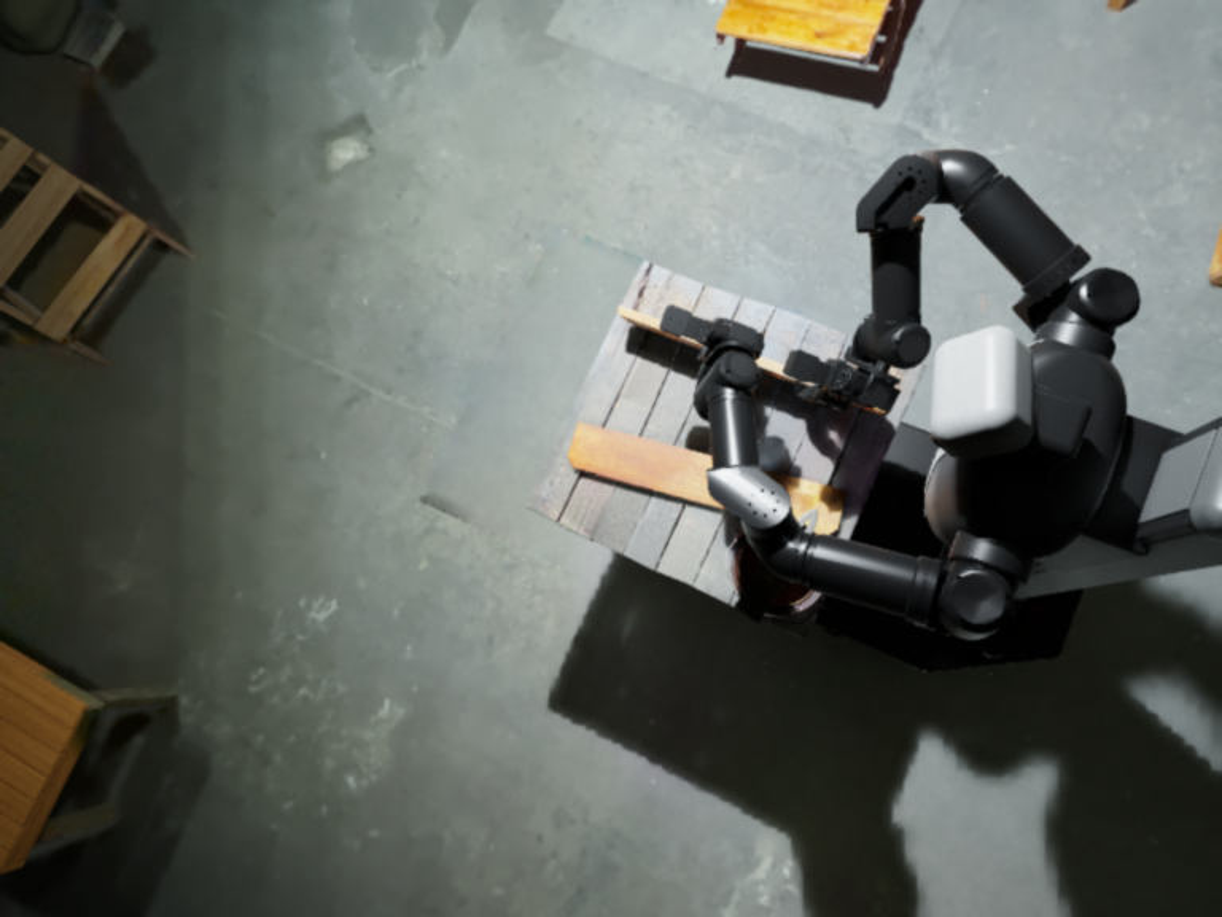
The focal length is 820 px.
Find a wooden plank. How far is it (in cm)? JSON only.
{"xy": [629, 460], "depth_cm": 170.9}
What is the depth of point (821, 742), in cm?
230.0
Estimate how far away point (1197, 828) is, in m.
2.102
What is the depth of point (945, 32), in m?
2.704
